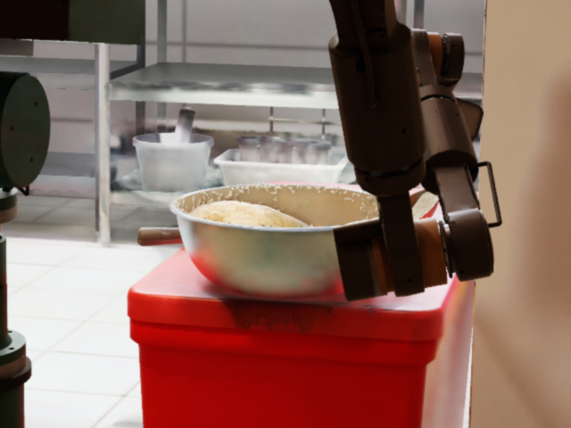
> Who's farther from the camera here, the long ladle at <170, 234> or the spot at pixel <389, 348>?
The long ladle at <170, 234>
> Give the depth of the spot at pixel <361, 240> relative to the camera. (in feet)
5 feet
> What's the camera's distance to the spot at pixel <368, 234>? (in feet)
5 feet
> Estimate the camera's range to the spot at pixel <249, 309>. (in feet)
7 feet
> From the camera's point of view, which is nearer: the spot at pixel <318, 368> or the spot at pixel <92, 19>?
The spot at pixel <92, 19>
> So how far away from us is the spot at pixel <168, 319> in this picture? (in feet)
8 feet
